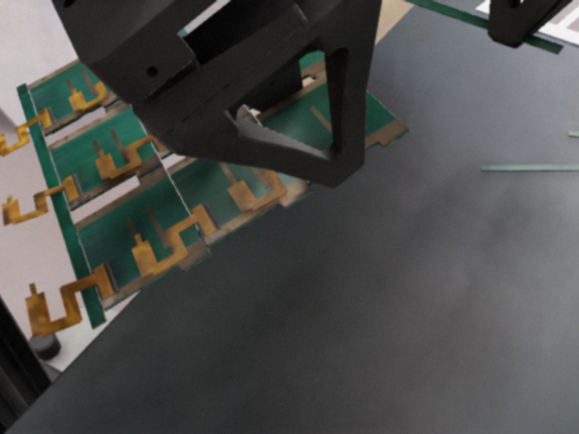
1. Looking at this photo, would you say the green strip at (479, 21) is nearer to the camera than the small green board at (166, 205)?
no
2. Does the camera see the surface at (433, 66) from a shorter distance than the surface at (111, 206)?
no
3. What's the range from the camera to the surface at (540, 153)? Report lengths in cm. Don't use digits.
forty centimetres
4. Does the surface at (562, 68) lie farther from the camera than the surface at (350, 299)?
yes
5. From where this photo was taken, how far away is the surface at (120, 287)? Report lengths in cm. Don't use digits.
twenty-two centimetres
